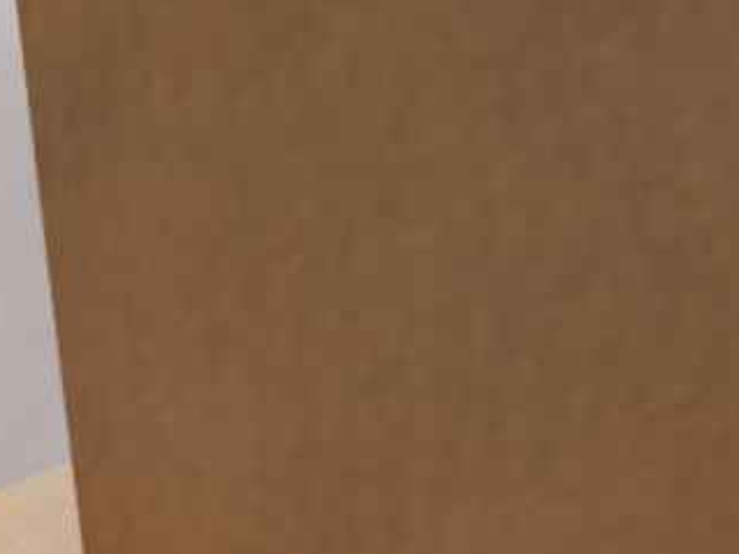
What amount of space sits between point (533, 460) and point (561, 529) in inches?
0.40

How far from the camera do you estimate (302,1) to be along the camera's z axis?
0.291m

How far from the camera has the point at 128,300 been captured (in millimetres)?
318

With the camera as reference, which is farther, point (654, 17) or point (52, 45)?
point (52, 45)

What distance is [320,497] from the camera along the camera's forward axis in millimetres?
308

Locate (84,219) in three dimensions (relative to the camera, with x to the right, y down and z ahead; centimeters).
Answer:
(-4.2, -0.9, 31.9)

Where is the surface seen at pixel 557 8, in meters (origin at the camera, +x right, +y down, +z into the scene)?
(0.023, -0.034, 0.272)

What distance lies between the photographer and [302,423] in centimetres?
30.7

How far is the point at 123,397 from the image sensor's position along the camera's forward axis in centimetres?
32.3

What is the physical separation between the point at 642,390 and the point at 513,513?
1.08 inches

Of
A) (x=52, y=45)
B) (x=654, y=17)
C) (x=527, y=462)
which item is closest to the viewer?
(x=654, y=17)

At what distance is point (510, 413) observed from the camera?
0.947ft

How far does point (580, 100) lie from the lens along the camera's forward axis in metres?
0.273

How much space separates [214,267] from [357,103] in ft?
0.116

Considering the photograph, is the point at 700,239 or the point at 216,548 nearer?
the point at 700,239

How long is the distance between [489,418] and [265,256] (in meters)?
0.040

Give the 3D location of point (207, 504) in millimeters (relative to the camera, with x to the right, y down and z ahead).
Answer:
(-24, 34, 319)

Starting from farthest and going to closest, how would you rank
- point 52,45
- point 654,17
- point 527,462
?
point 52,45 → point 527,462 → point 654,17

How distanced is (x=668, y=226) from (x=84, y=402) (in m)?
0.101

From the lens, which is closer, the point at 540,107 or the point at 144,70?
the point at 540,107

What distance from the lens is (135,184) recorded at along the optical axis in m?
0.313

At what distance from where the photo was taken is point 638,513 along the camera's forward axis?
0.926 feet
